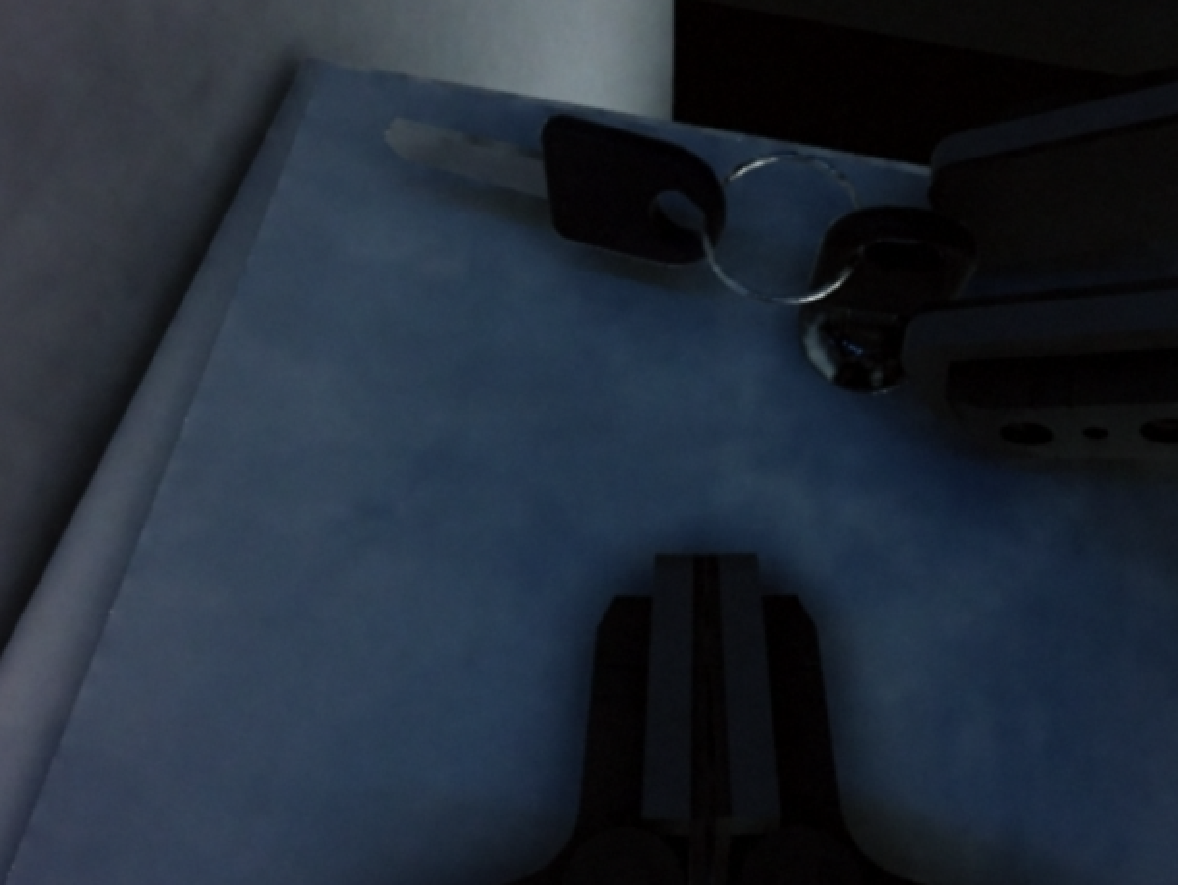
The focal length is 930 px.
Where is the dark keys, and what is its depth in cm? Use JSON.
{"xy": [877, 285], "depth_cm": 12.9}
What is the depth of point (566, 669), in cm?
13.7
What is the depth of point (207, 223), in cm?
18.4
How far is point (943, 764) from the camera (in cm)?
13.2
